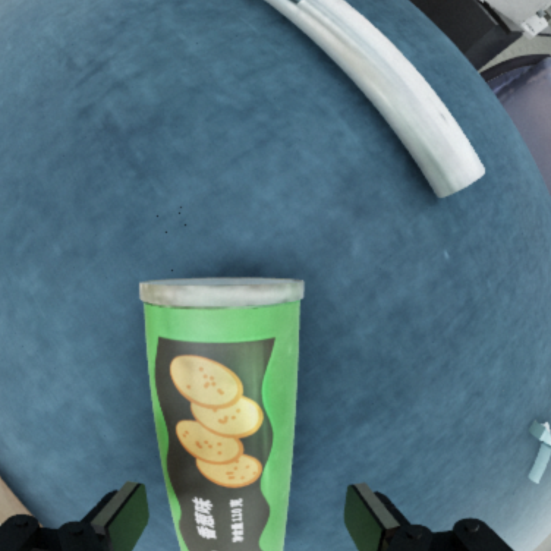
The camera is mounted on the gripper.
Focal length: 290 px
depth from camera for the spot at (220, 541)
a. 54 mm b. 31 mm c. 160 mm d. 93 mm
d. 93 mm
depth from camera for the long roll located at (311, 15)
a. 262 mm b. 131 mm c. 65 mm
b. 131 mm
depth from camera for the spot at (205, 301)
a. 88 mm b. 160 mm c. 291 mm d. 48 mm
a. 88 mm
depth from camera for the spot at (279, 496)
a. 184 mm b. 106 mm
b. 106 mm
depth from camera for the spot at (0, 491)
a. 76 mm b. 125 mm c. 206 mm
b. 125 mm
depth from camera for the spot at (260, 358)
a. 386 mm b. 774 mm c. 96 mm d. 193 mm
c. 96 mm
